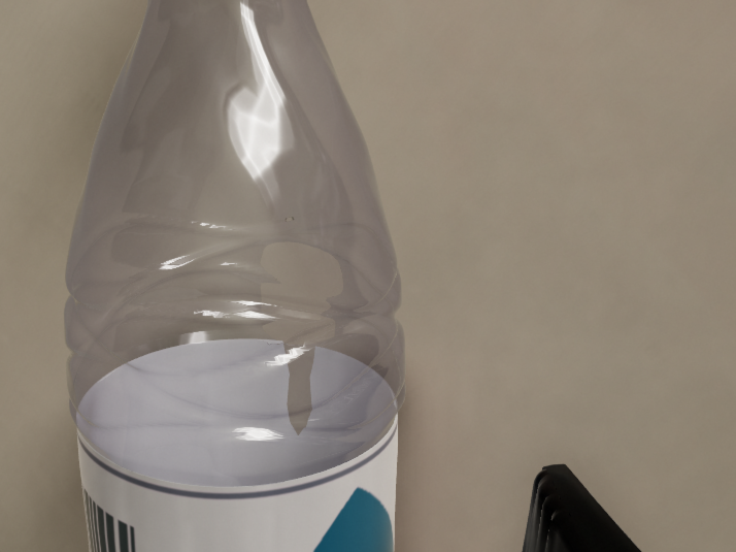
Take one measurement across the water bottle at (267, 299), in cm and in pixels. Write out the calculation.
Real size ≈ 5.7 cm
Edge pixels: (67, 299), (401, 299)
Apparent size = 401 - 67 = 334 px
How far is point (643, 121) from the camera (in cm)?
15.8
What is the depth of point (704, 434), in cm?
17.1
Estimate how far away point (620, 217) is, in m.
0.164
